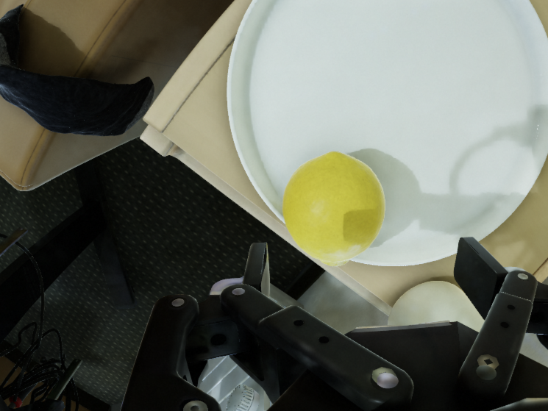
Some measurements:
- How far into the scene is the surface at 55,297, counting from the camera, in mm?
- 1158 millimeters
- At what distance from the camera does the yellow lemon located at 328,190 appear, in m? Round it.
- 0.21 meters
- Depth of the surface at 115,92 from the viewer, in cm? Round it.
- 32 centimeters
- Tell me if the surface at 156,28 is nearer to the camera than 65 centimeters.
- yep
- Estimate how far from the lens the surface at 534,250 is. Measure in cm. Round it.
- 30 centimeters
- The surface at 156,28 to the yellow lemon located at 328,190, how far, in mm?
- 276 millimeters
